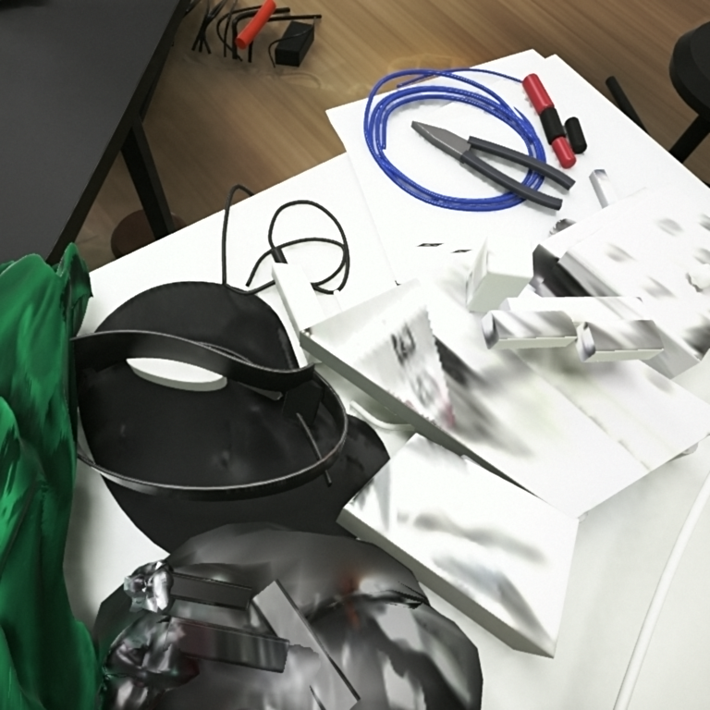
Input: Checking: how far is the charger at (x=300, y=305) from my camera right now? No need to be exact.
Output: 50cm
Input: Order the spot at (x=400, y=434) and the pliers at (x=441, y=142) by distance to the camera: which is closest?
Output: the spot at (x=400, y=434)
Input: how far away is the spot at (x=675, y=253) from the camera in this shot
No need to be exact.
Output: 51cm
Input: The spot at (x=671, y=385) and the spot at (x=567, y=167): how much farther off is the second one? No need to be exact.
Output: 19cm
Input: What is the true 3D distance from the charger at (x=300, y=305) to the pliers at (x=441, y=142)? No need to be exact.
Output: 28cm
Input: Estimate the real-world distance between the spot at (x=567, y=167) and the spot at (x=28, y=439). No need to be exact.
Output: 62cm
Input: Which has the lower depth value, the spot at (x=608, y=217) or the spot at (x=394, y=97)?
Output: the spot at (x=608, y=217)
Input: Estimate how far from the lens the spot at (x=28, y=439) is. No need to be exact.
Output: 35cm
